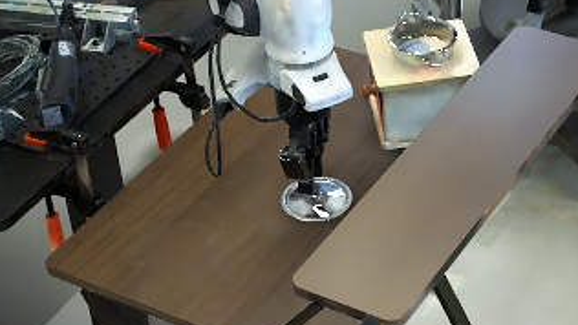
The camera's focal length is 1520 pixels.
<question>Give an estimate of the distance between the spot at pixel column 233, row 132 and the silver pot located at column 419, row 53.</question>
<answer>0.31 m</answer>
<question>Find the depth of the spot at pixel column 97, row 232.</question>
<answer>2.08 m</answer>
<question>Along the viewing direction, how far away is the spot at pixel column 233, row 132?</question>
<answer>2.24 m</answer>
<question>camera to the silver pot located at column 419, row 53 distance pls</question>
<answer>2.12 m</answer>
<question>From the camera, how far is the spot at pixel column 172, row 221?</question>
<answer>2.09 m</answer>
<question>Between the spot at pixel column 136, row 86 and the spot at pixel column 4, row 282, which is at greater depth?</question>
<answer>the spot at pixel column 4, row 282</answer>
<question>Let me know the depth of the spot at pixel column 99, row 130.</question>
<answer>2.15 m</answer>
